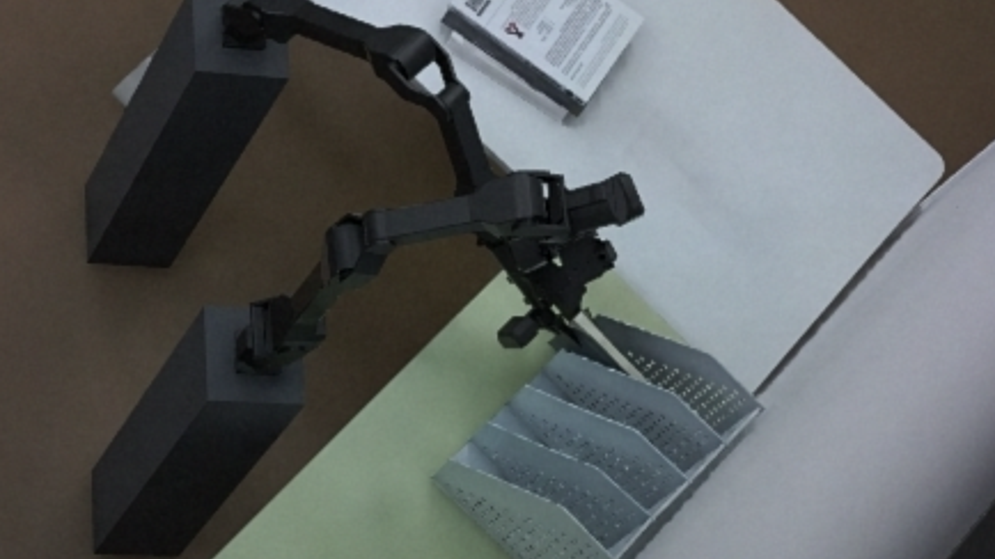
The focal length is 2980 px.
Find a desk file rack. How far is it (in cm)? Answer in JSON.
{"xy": [562, 521], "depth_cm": 403.0}
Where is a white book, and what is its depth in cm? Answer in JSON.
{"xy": [535, 30], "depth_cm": 448.8}
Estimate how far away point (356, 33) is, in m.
4.103
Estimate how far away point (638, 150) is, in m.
4.542
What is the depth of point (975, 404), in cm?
255.2
